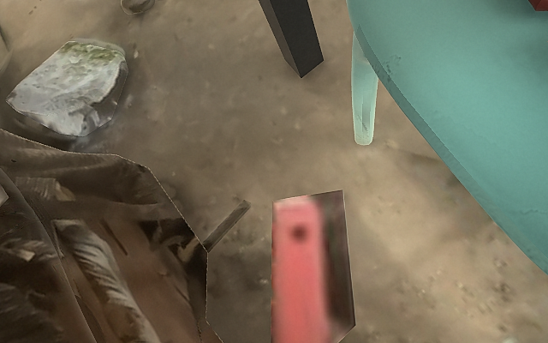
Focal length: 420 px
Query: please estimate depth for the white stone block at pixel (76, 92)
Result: approx. 680mm
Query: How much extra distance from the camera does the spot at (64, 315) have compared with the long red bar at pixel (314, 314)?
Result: approx. 223mm
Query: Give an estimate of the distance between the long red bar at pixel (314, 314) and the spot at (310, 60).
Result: approx. 566mm
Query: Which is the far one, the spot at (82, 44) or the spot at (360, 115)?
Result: the spot at (82, 44)
